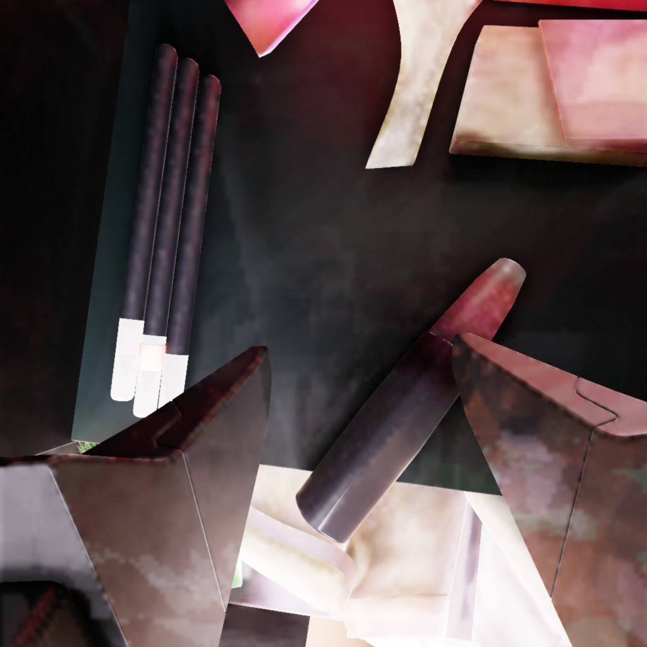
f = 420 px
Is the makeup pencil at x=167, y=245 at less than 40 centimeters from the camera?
Yep.
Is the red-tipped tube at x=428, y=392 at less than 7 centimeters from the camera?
Nope.
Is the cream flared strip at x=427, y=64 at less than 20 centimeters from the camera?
Yep.
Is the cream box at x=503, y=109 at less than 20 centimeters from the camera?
Yep.
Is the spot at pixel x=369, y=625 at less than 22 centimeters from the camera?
Nope.
